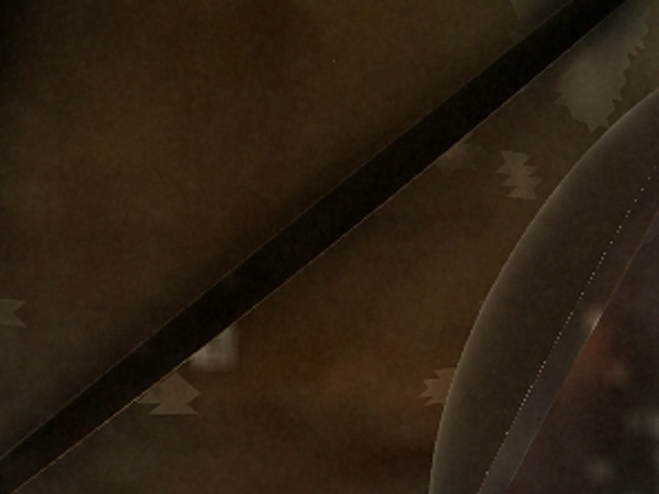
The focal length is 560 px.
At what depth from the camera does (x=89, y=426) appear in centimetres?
8.8

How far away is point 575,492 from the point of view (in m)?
0.127

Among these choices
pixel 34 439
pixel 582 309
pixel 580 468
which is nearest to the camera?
pixel 582 309

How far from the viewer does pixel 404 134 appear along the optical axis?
94 mm

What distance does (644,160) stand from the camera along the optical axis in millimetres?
51

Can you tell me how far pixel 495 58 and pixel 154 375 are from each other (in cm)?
8.4

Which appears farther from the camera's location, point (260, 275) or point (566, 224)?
point (260, 275)

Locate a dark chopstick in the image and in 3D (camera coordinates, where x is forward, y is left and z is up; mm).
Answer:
(171, 335), at (88, 26, -15)

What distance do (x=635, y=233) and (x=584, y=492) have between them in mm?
115

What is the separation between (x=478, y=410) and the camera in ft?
0.196

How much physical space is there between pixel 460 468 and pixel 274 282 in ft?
0.143

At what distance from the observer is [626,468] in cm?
13.3

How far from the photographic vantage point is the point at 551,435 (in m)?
0.126

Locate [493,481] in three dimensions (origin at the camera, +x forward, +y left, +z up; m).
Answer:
(0.047, -0.014, -0.022)

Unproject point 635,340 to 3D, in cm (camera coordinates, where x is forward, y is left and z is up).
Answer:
(13.4, -8.1, -2.8)

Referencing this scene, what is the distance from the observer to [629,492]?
131 mm

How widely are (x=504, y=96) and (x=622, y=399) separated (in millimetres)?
94

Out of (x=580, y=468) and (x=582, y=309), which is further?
(x=580, y=468)
